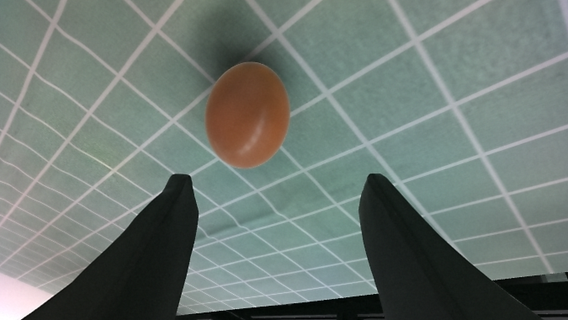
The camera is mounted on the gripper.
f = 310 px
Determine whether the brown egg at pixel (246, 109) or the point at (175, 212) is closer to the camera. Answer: The point at (175, 212).
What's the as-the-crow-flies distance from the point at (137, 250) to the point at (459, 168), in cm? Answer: Approximately 17.4 cm.
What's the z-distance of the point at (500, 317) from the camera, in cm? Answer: Approximately 5.5 cm.
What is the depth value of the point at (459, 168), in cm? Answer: Approximately 17.9 cm.
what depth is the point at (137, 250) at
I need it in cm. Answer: Approximately 7.0 cm.
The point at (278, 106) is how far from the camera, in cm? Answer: Approximately 13.7 cm.
